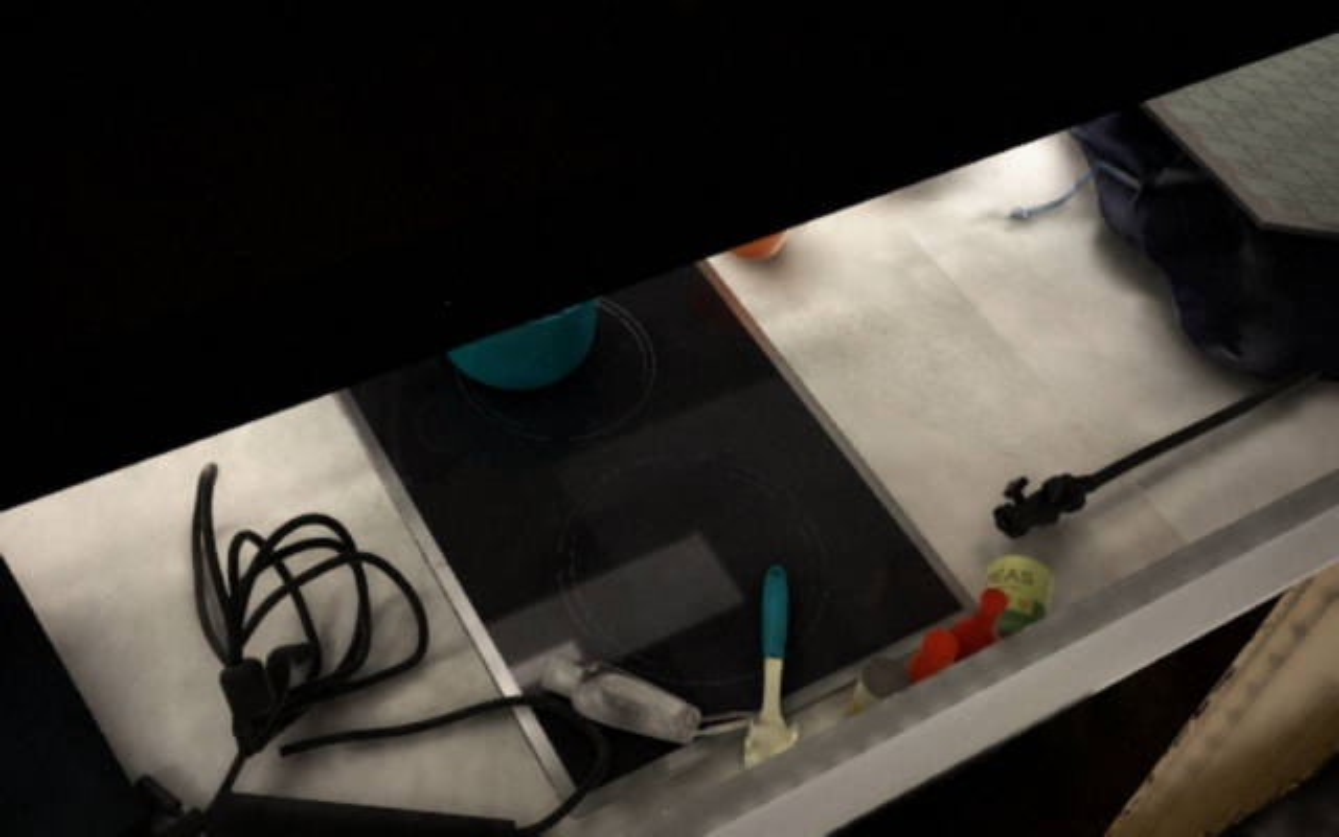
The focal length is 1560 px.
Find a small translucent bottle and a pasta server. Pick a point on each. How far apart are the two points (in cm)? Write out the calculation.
Small translucent bottle: pixel (611, 708), depth ≈ 92.4 cm
Pasta server: pixel (775, 632), depth ≈ 97.6 cm
Difference in the image plane ≈ 10.7 cm
Depth difference = 97.6 - 92.4 = 5.2 cm
Straight-line distance = √(difference in the image plane² + depth difference²) = √(10.7² + 5.2²) = 11.9 cm
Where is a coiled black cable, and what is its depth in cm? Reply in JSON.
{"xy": [256, 697], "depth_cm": 87.8}
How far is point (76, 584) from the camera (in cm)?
97.1
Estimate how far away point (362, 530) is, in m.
1.015
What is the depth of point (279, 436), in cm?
105.6
